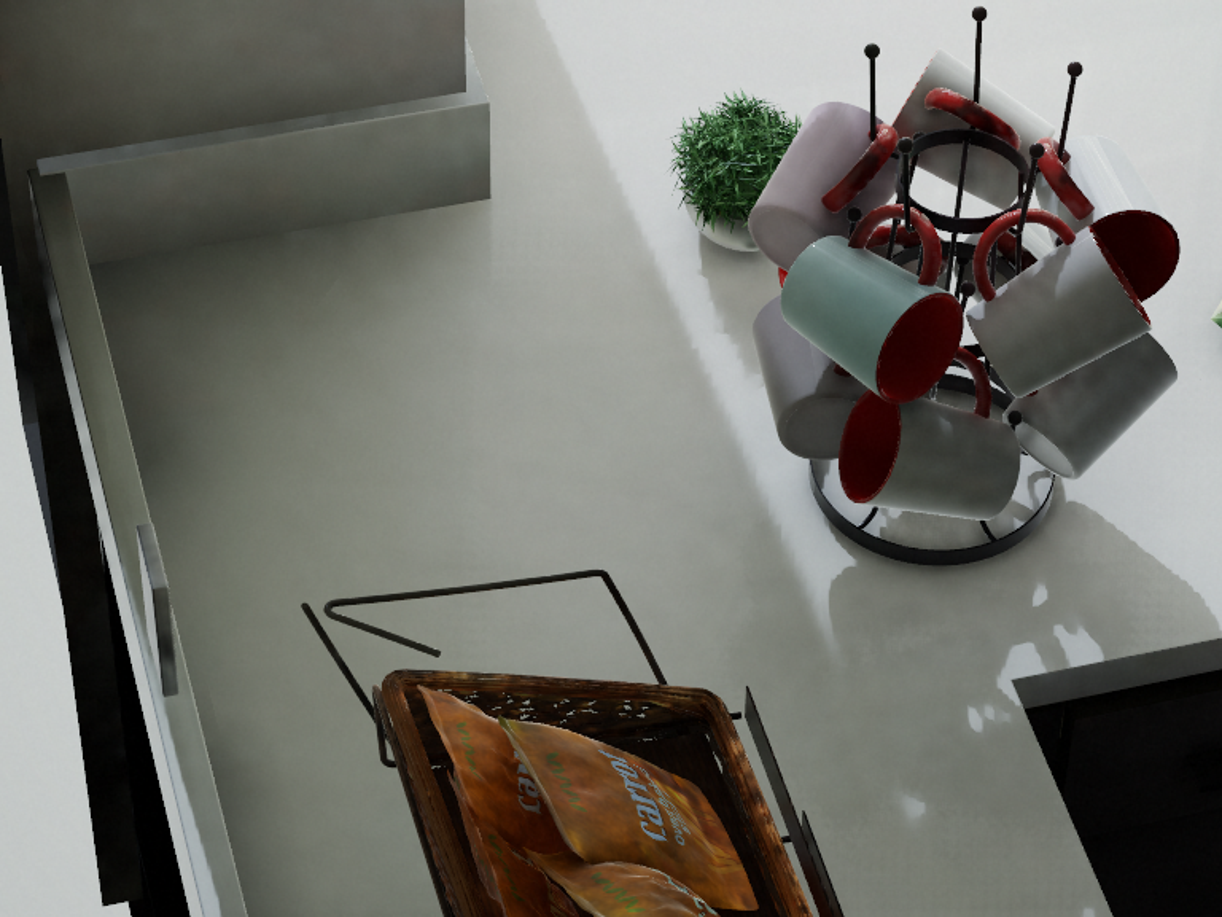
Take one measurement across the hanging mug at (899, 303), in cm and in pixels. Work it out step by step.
Actual span ≈ 12.7 cm
Endpoints: (819, 240), (957, 349)
Span in the image = √((957 - 819)² + (349 - 240)²) = 176 px
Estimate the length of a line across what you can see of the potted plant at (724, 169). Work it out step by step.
Actual span ≈ 11.7 cm
Endpoints: (702, 233), (749, 97)
Span in the image = √((749 - 702)² + (233 - 97)²) = 144 px
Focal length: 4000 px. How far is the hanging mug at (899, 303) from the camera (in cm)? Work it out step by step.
Depth = focal length · actual span / span in the image = 4000 · 12.7 / 176 = 288.6 cm
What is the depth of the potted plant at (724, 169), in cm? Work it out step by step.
Depth = focal length · actual span / span in the image = 4000 · 11.7 / 144 = 325.0 cm
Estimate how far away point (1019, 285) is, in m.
2.842
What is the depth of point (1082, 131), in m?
3.387
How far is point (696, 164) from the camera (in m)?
3.204
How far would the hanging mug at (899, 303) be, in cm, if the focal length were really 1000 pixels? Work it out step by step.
Depth = focal length · actual span / span in the image = 1000 · 12.7 / 176 = 72.2 cm
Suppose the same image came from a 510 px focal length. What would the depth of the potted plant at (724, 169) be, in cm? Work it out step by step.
Depth = focal length · actual span / span in the image = 510 · 11.7 / 144 = 41.4 cm
